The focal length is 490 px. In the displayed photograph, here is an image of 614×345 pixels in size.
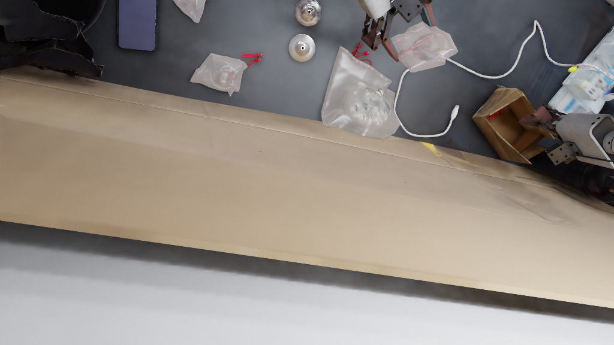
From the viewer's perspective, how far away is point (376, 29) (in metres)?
0.680

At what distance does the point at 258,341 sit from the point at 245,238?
0.072 metres

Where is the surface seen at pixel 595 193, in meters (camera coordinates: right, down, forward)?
(0.531, 0.039, 0.900)

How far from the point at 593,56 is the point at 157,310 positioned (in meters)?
1.097

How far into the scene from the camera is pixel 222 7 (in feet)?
3.030

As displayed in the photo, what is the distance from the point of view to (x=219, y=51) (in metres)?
0.944

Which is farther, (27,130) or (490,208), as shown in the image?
(490,208)

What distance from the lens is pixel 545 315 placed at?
19.34 inches

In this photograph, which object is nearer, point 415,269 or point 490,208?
point 415,269

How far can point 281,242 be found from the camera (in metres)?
0.366

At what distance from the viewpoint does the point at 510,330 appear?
44.1 cm

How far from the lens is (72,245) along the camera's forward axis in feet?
1.302

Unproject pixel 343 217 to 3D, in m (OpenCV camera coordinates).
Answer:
(0.035, 0.043, 0.461)

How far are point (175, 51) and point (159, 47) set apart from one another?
0.099ft

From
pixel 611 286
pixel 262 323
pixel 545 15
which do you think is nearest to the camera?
pixel 262 323

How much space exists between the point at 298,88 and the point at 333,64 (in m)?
0.085

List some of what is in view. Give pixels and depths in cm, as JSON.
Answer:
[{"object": "translucent bag", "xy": [435, 44], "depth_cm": 72.0}, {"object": "silver disc", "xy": [295, 45], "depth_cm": 96.0}, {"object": "phone", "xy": [144, 26], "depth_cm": 90.1}, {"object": "white charging cable", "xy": [574, 69], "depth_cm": 97.7}]

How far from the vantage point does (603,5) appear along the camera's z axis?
3.477 ft
